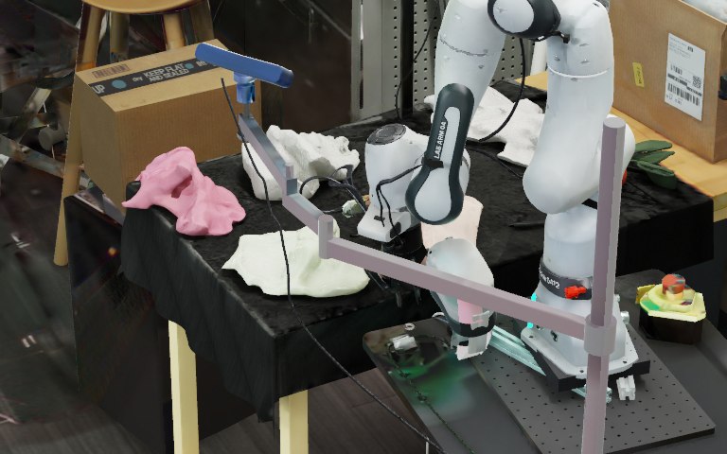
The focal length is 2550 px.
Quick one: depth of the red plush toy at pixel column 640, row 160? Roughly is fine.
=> roughly 16 ft
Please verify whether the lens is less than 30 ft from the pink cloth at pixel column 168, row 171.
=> yes
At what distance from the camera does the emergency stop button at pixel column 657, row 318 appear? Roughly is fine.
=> roughly 15 ft
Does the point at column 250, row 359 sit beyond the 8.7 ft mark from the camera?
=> yes
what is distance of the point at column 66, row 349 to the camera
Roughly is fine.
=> roughly 20 ft
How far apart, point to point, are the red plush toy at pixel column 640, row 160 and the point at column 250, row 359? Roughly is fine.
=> roughly 3 ft
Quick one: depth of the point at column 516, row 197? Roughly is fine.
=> roughly 16 ft
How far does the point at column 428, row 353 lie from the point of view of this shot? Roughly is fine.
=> roughly 15 ft
